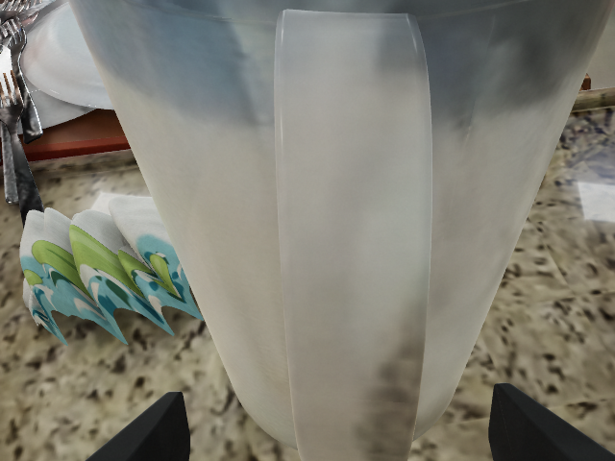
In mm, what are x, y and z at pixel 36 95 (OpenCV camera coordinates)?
(-234, -117, 496)

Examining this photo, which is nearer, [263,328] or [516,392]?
[516,392]

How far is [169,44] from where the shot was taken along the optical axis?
0.390ft

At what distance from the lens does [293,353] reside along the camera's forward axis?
0.10 meters

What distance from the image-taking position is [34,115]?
0.47 m

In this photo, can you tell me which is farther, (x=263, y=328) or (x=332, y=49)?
(x=263, y=328)

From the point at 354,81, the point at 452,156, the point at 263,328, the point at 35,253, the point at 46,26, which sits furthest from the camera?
the point at 46,26

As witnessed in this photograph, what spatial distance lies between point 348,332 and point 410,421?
0.090 feet

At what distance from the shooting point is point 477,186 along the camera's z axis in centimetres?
14.8

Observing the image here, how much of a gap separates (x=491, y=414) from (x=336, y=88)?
0.229ft

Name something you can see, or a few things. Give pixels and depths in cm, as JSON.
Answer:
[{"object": "metal utensil", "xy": [30, 191], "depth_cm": 42.2}, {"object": "patterned cloth", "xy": [79, 279], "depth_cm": 33.6}]

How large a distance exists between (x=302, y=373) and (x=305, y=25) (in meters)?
0.06

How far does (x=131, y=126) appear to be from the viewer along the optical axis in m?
0.16

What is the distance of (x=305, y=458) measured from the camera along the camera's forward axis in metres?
0.13

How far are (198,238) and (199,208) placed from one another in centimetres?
1.8

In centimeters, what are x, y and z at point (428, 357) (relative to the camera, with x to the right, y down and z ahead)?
(4.5, 4.8, 21.6)

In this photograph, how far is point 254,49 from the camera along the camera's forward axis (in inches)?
4.41

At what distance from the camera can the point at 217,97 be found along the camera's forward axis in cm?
12.4
